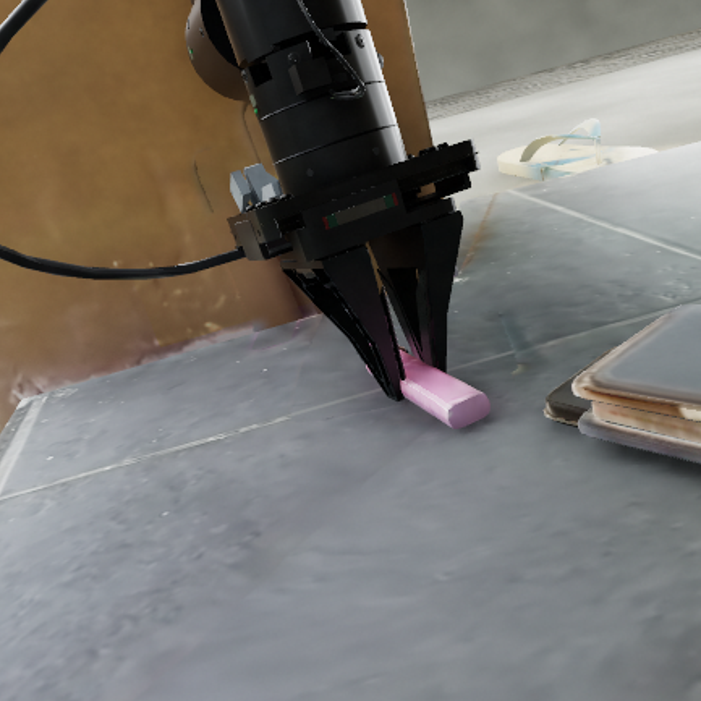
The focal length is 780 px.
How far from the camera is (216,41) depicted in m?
0.371

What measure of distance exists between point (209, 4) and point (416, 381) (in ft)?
0.632

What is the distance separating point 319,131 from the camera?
32.3 centimetres

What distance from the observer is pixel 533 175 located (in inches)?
37.53

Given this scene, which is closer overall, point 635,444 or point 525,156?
point 635,444

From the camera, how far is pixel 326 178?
32.7 cm

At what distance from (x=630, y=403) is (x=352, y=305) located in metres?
0.125

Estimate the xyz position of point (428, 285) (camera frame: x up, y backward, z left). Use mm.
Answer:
(28, -345, -34)

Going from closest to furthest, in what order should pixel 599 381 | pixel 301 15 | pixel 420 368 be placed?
pixel 599 381 < pixel 301 15 < pixel 420 368

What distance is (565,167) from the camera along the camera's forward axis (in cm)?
89.9

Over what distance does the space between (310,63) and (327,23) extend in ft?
0.062

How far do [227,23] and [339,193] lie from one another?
0.083 m

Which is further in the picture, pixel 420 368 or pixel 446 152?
pixel 420 368

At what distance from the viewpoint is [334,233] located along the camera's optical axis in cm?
31.9

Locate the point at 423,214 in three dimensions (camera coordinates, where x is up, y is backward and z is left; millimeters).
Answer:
(57, -331, -31)

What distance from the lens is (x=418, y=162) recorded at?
1.083 ft

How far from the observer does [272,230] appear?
31.3 cm

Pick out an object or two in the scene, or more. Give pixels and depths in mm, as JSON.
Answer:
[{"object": "pink stick", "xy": [429, 384], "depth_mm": 346}]
